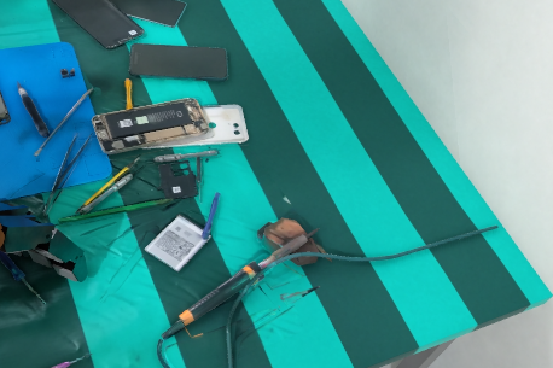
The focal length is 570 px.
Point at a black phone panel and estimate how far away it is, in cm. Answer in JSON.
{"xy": [93, 9], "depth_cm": 93.9}
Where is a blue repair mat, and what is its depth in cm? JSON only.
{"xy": [0, 164], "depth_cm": 74.2}
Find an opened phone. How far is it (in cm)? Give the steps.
Position in the image: (157, 124)
Opposite edges: (96, 136), (203, 114)
Apparent size = sqrt((203 - 96)^2 + (136 - 114)^2) = 109 px
True size ≈ 15.5 cm
Distance from the camera = focal length * true size / apparent size = 570 * 15.5 / 109 = 81.1 cm
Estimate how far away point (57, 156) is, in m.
0.77
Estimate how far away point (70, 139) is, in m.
0.78
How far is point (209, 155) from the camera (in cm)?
80.8
